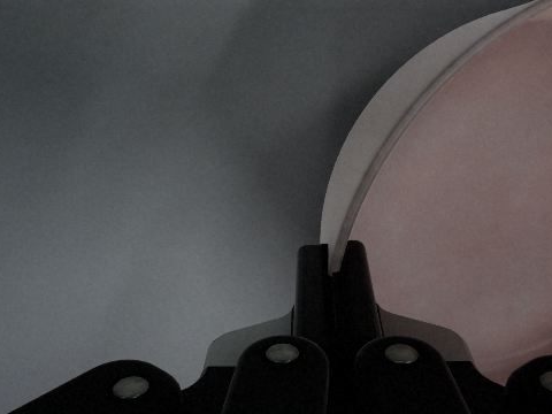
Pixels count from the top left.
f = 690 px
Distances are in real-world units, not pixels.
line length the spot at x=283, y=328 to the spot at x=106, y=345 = 3.4 inches
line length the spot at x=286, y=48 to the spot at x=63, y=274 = 3.0 inches
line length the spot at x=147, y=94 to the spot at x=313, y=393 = 3.9 inches
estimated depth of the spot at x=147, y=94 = 6.3 inches
